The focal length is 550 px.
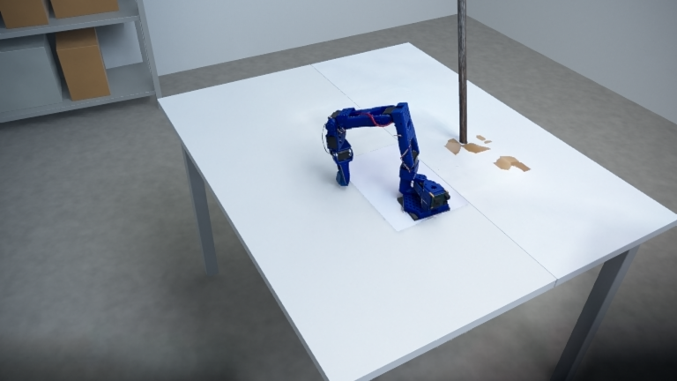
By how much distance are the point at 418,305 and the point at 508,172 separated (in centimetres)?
52.8

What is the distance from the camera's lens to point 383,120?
119.6cm

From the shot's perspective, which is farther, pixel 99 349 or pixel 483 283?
pixel 99 349

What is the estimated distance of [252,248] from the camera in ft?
3.905

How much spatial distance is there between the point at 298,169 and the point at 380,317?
50.6 cm

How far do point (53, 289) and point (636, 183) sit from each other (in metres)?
2.589

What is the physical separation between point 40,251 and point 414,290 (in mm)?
1726

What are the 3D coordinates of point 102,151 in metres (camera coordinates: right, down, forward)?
(-1.177, -0.196, 2.744)

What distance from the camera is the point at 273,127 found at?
1573 millimetres

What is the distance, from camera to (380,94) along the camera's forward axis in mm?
1738

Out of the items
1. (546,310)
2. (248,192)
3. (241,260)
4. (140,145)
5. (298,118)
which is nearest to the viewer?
(248,192)

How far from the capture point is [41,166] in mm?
2635

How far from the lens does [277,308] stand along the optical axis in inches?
78.63

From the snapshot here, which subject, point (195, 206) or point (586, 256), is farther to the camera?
point (195, 206)

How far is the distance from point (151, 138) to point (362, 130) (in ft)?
5.411

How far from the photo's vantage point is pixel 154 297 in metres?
2.022

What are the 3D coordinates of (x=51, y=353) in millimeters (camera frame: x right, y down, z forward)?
(-954, 541, 1828)

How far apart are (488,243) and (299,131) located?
628 millimetres

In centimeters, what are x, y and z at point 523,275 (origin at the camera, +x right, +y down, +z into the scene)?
(38.5, 17.7, 114.6)

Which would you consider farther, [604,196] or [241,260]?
[241,260]

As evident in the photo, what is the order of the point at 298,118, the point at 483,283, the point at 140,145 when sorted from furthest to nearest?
1. the point at 140,145
2. the point at 298,118
3. the point at 483,283

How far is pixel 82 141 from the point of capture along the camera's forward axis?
9.208ft

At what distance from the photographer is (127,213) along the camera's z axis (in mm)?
2381
